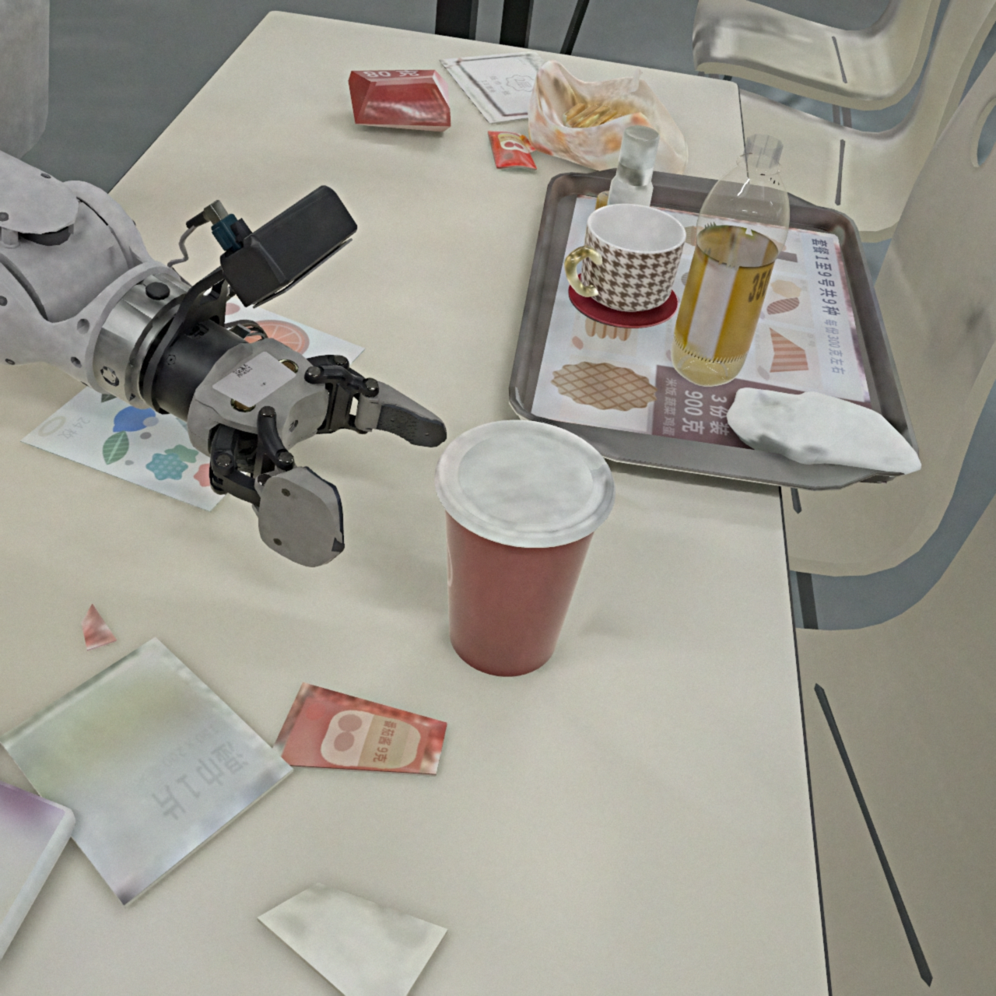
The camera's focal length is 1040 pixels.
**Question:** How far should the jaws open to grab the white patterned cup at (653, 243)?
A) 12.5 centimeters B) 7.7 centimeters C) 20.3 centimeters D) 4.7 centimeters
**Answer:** B

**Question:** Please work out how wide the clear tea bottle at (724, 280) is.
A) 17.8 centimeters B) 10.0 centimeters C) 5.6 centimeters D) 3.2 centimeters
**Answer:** C

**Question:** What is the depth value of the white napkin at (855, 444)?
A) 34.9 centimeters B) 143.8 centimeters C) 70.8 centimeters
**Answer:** C

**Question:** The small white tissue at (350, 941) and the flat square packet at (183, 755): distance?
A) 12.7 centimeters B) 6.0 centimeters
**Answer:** A

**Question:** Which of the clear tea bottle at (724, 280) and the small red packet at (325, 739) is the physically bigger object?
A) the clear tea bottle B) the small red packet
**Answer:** A

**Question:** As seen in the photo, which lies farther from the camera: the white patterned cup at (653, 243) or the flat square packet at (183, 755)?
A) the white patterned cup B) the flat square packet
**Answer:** A

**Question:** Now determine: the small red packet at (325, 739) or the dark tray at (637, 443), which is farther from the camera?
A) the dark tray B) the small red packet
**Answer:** A

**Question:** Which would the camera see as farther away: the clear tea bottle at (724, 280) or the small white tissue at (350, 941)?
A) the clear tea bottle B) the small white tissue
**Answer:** A

